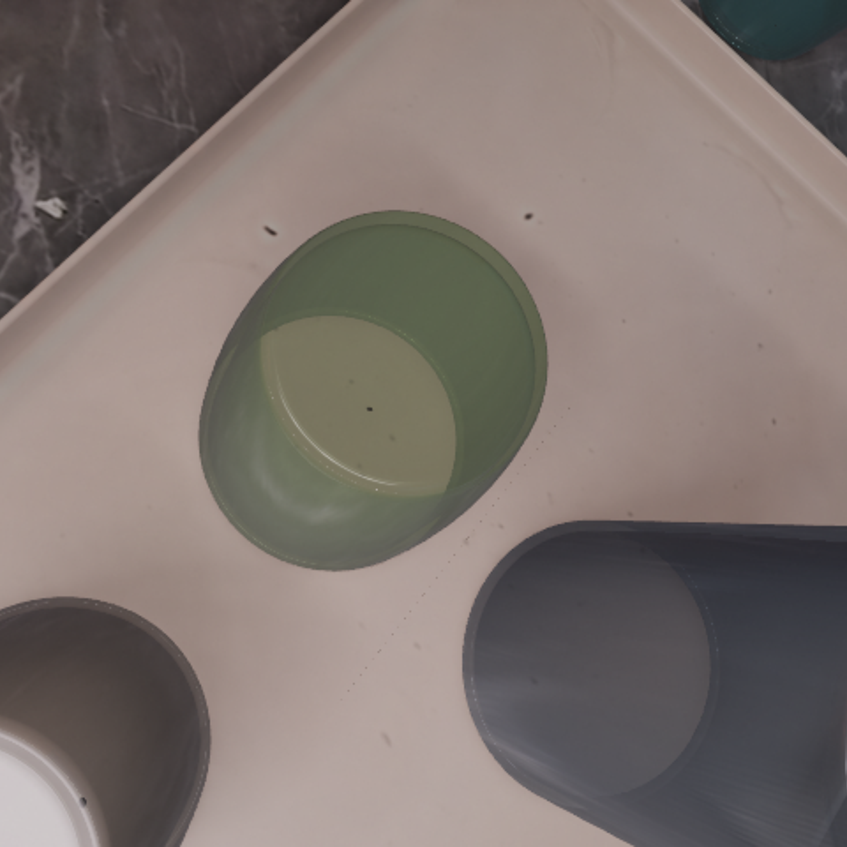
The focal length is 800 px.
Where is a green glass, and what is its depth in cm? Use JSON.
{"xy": [357, 382], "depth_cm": 13.9}
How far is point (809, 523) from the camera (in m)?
0.266
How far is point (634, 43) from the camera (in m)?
0.283
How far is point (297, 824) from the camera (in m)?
0.215
